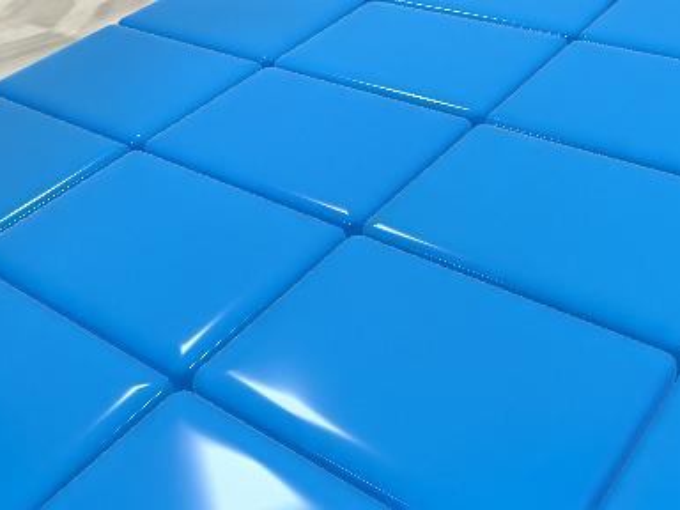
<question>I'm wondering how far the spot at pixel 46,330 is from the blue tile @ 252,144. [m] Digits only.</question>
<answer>0.052</answer>
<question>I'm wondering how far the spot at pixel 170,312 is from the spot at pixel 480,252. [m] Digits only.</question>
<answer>0.045</answer>
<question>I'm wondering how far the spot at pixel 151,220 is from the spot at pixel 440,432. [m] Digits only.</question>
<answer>0.064</answer>
